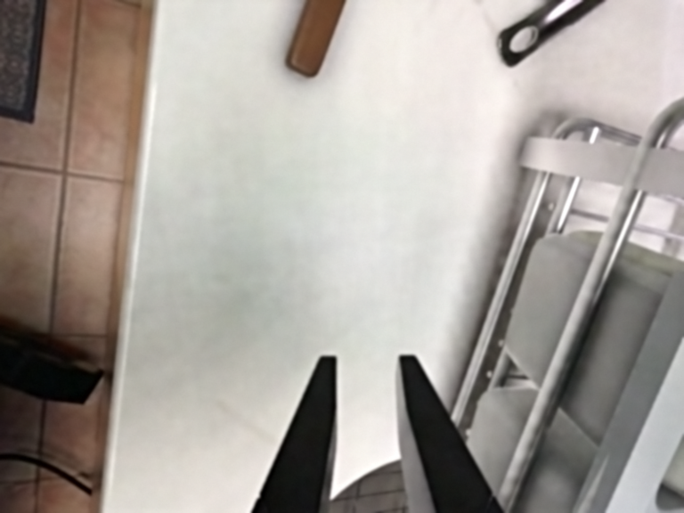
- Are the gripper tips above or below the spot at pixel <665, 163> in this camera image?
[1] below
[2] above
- 1
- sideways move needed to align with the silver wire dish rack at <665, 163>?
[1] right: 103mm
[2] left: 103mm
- 1
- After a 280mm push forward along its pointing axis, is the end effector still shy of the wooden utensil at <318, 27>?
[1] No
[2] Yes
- 1
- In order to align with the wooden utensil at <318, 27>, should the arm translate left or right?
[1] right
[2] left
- 2
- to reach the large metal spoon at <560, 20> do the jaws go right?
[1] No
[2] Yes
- 2
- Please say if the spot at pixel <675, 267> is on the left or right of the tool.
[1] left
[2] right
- 2
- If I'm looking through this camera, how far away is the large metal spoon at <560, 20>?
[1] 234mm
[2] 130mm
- 1
